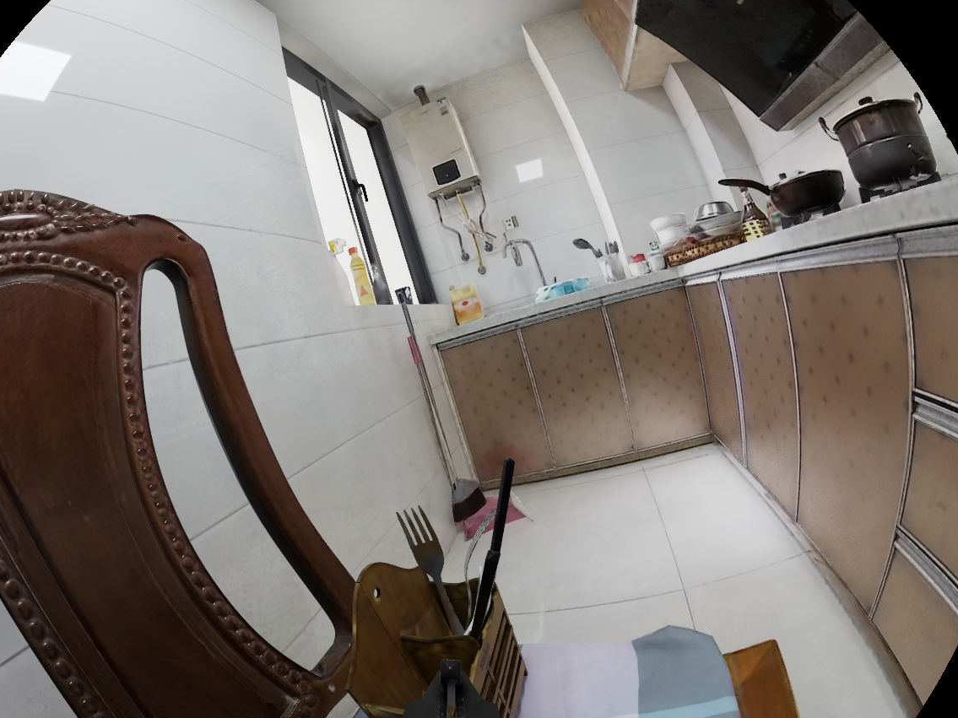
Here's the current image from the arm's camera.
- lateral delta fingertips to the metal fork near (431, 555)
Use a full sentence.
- Relative to the jaws, the side-to-side position of the metal fork near (431, 555) is 16 mm to the left.
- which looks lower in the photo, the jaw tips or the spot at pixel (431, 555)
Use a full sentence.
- The jaw tips are lower in the photo.
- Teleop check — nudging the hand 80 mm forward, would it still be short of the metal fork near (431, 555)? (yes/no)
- yes
